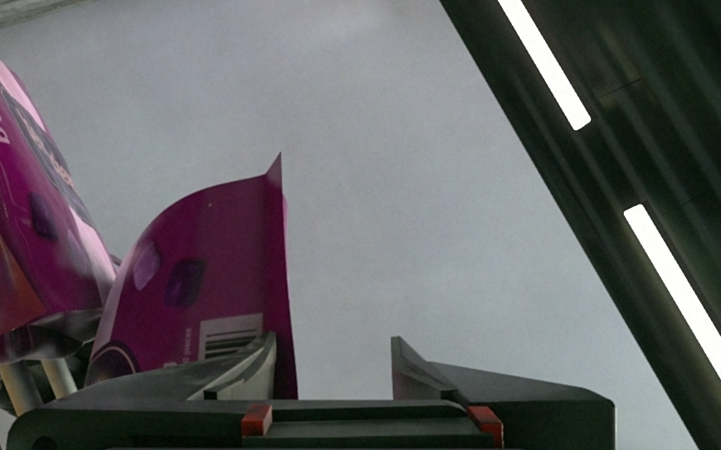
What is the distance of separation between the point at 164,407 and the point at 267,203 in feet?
0.331

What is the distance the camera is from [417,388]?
0.110 metres

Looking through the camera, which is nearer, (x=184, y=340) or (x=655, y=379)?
(x=184, y=340)

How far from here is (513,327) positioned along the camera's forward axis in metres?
0.767

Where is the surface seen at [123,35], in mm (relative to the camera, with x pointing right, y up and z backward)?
(-322, 258, -773)

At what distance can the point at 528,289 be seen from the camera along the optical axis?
2.580 feet

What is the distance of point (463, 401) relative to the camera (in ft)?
0.269

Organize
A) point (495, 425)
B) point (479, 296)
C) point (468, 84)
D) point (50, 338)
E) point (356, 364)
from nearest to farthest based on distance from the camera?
point (495, 425) → point (50, 338) → point (356, 364) → point (479, 296) → point (468, 84)

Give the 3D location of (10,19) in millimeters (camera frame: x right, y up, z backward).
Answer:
(-456, 268, -738)

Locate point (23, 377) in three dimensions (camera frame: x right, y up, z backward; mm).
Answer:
(-138, -62, -229)

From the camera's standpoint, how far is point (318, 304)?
725 millimetres

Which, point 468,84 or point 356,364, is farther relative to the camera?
point 468,84

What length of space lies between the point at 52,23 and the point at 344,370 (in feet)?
1.965

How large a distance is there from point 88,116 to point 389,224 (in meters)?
0.417

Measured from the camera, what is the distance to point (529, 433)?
0.078m

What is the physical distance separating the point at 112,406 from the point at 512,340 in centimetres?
73.9

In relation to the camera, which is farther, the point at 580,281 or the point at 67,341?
the point at 580,281

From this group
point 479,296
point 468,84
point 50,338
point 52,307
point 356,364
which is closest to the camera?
point 52,307

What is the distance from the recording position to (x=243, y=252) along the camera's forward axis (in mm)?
167

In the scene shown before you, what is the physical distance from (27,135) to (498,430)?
0.633 feet

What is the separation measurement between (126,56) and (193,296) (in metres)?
0.701

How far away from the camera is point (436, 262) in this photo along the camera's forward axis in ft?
2.531

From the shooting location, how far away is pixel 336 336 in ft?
2.357
